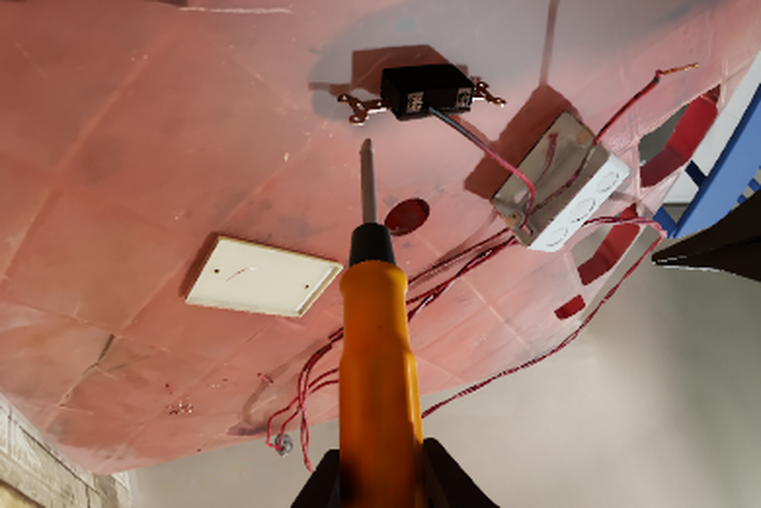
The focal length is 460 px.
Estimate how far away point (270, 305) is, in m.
0.392
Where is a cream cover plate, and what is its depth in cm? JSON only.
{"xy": [266, 284], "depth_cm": 36.7}
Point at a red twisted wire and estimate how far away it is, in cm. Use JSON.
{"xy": [281, 444], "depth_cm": 70.0}
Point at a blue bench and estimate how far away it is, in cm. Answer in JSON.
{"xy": [732, 170], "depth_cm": 122.3}
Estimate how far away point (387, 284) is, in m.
0.128
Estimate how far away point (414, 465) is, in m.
0.100
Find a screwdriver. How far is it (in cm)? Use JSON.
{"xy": [369, 454], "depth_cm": 9.9}
